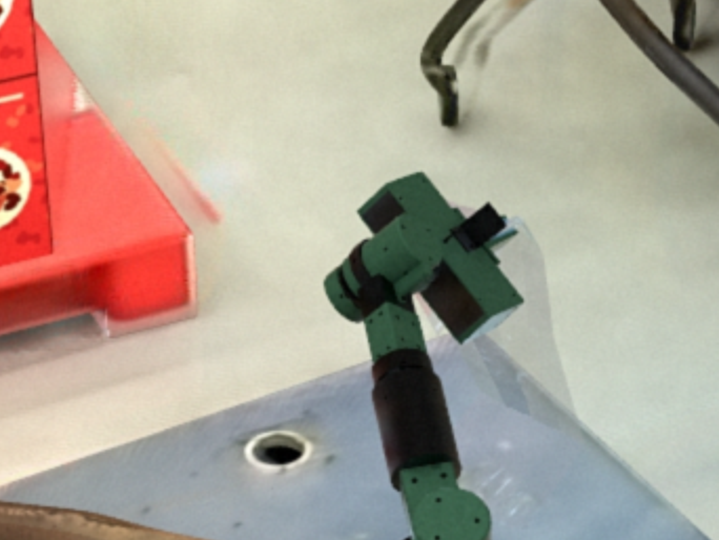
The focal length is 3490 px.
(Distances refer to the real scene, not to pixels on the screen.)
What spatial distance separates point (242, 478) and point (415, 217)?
0.689 meters

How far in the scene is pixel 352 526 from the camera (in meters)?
3.523

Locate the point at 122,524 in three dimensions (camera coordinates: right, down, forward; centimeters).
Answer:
(-23.4, 25.2, 344.6)

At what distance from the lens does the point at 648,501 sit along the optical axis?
354.6cm

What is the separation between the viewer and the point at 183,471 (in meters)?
3.609

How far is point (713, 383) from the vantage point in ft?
16.762

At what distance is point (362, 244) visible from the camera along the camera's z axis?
2987 millimetres

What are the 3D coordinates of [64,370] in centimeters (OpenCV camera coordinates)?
(-43.8, 15.0, 517.1)

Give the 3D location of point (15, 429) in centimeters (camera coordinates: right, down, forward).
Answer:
(-49.8, 23.2, 504.7)

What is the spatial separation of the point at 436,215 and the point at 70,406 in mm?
2018

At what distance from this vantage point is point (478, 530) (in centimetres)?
270.7

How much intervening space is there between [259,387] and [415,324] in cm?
218.1

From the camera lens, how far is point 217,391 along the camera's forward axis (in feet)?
16.787

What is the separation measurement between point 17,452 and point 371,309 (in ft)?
6.943

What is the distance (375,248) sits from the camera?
2.965 meters

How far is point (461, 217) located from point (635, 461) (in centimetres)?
181.8

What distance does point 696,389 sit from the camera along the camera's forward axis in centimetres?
509.6
